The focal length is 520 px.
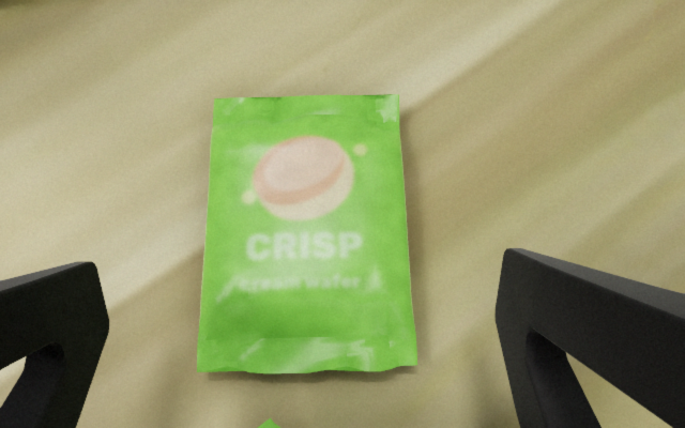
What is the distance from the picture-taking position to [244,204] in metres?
0.126

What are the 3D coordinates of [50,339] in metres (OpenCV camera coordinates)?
(-0.042, 0.018, 0.075)

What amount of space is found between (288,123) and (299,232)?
0.100 feet

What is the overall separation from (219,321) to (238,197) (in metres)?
0.030

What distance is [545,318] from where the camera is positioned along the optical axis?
2.73 inches

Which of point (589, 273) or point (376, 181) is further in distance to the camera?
point (376, 181)

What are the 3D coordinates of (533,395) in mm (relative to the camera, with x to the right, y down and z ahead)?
(27, 26, 74)

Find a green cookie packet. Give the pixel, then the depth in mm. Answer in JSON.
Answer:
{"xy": [316, 215], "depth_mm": 124}

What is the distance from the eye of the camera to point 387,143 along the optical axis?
13.2 cm

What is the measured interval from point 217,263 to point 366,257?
0.035m

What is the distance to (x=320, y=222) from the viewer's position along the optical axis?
124 mm

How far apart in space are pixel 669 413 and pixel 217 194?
0.104 m

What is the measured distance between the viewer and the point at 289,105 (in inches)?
5.62

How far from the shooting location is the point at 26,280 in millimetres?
71

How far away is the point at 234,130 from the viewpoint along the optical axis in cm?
13.4

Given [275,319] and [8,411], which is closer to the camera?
[8,411]

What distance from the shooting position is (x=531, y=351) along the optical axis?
0.251 ft

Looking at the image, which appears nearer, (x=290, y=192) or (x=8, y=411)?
(x=8, y=411)
